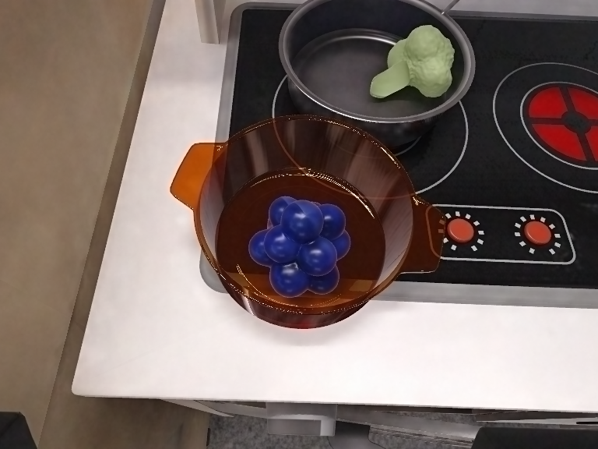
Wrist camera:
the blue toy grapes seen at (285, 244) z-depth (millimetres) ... 160
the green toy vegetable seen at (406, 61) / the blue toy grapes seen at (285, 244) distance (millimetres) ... 125
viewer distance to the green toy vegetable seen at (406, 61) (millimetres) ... 217
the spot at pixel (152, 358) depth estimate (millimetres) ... 167
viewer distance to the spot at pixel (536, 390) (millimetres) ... 172
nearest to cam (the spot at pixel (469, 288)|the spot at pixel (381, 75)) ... spot at pixel (469, 288)
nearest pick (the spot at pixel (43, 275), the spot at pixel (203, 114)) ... spot at pixel (43, 275)
